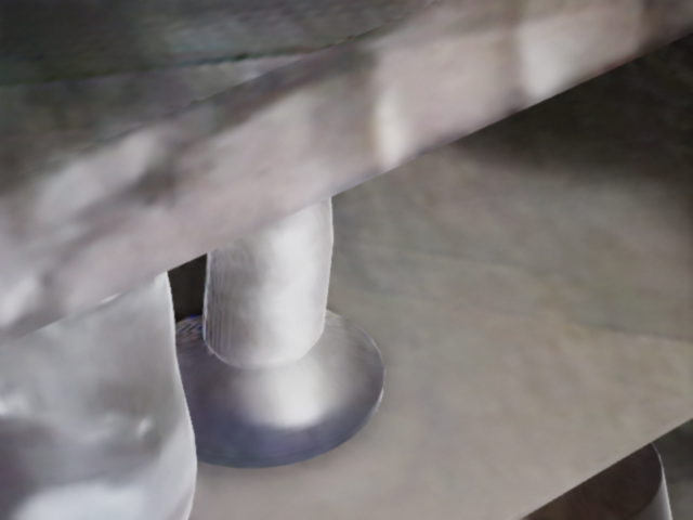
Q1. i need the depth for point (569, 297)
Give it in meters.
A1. The depth is 0.543 meters.

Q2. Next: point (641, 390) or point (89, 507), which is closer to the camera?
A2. Closer: point (89, 507)

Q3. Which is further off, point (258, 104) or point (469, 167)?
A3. point (469, 167)

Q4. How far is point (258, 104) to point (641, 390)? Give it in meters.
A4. approx 0.179 meters

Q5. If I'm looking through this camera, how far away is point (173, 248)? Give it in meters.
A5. I'd say 0.375 meters.

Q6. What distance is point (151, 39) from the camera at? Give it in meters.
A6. Close to 0.376 meters.

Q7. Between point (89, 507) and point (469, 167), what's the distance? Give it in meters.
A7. 0.200 meters

